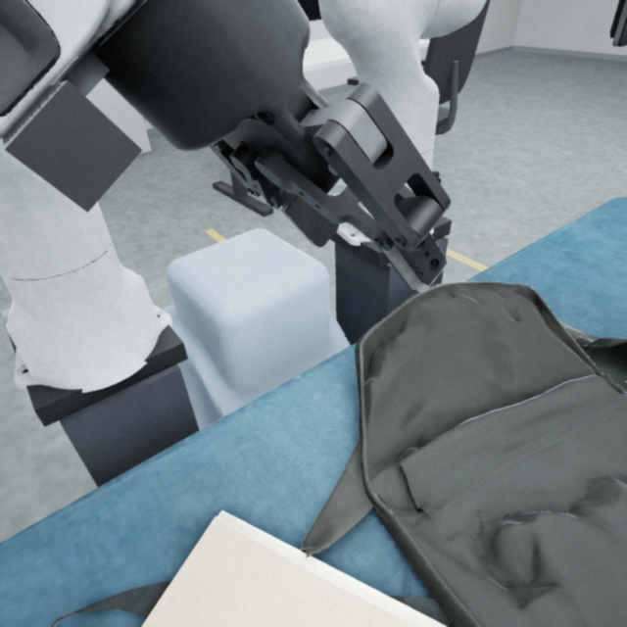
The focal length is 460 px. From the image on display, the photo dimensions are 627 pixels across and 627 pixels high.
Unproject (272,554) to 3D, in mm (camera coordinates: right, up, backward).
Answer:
(-32, -193, -363)

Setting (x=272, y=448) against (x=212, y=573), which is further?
(x=272, y=448)

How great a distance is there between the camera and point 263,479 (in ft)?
1.42

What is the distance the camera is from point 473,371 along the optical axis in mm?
471

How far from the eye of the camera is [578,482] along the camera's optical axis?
388mm

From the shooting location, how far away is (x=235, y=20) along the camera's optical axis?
146mm

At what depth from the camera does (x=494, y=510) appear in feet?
1.23

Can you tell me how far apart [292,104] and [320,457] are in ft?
1.17

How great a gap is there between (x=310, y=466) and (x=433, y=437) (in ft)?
0.40

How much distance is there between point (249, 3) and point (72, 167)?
0.08 meters

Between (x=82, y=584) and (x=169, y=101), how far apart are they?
1.250 ft

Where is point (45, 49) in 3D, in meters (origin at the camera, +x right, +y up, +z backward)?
(-0.074, 0.073, -0.126)

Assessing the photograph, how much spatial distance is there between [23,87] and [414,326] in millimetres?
414

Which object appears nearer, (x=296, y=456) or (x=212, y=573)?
(x=212, y=573)

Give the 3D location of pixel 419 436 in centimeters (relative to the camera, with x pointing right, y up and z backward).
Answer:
(10.3, -11.9, -44.1)

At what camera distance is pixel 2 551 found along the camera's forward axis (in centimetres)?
38.9

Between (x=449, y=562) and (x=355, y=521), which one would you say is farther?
(x=355, y=521)

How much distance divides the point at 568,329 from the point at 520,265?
0.579 ft

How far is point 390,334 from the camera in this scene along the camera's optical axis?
1.624 feet

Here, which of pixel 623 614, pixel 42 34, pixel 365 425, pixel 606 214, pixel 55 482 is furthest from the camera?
pixel 55 482

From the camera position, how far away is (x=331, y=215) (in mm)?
192

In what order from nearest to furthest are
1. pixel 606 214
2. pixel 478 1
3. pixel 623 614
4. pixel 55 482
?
pixel 623 614
pixel 478 1
pixel 606 214
pixel 55 482

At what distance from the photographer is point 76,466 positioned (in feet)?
4.46
